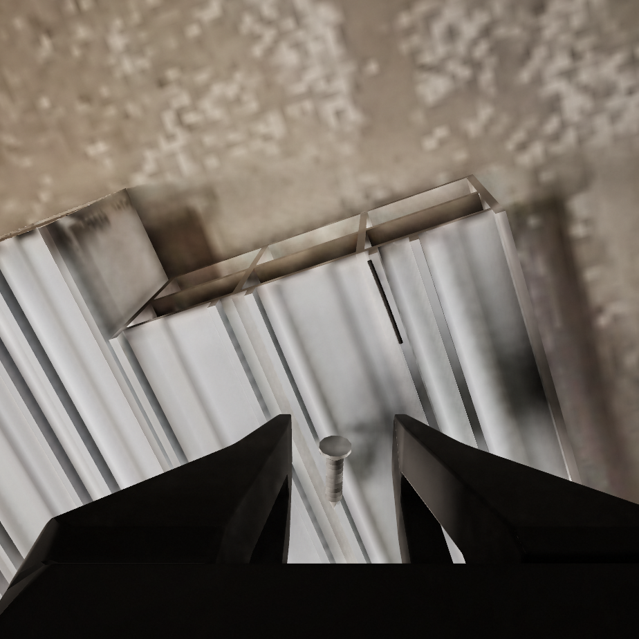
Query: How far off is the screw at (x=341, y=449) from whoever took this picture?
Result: 144 millimetres.
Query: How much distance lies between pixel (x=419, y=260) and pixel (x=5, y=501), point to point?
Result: 126 millimetres.
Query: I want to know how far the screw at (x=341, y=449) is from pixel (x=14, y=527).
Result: 95 millimetres.
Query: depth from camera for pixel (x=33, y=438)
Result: 160 millimetres.
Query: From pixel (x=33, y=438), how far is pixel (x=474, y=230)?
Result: 118 millimetres.
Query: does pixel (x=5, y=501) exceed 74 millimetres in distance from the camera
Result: Yes.
